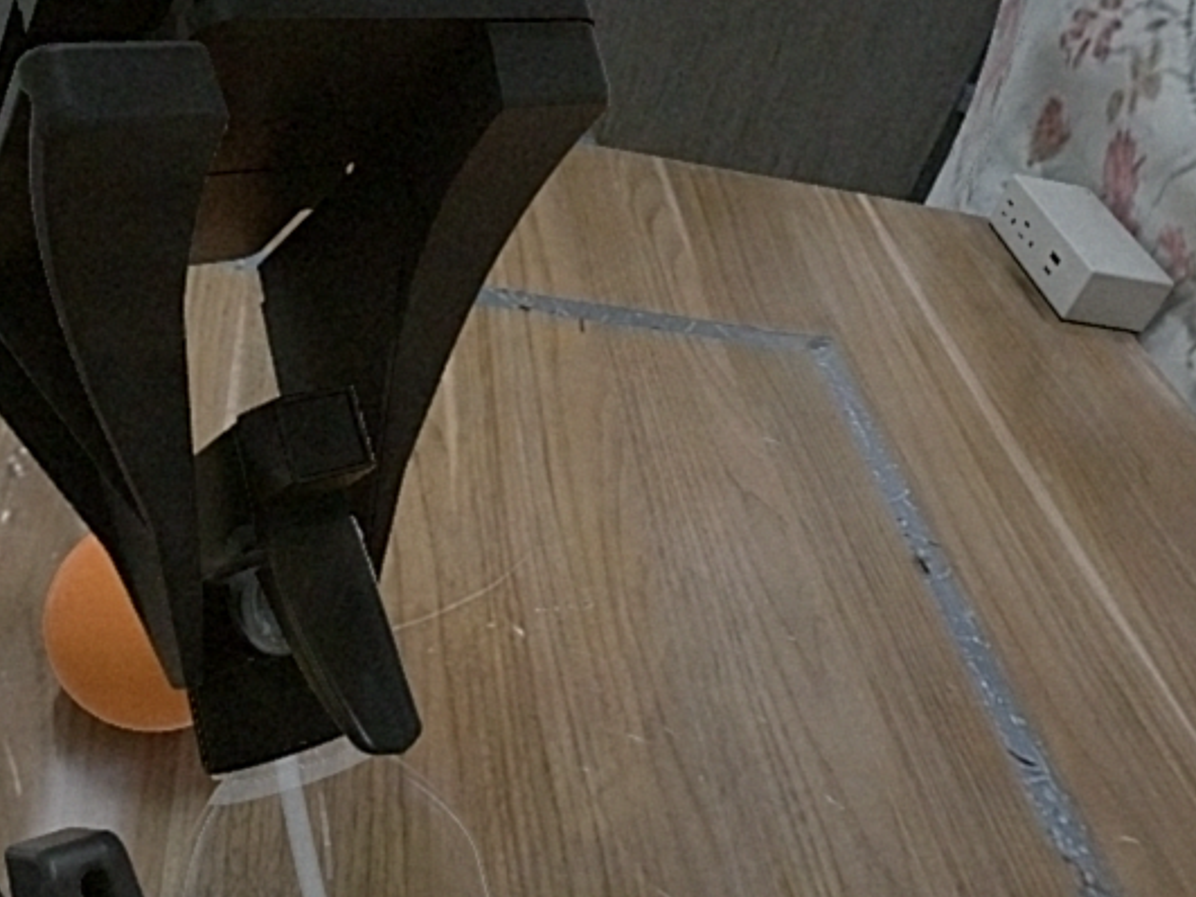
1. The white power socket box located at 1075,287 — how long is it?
15cm
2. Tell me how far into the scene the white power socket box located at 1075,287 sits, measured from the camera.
82cm
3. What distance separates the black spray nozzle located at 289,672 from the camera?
21cm
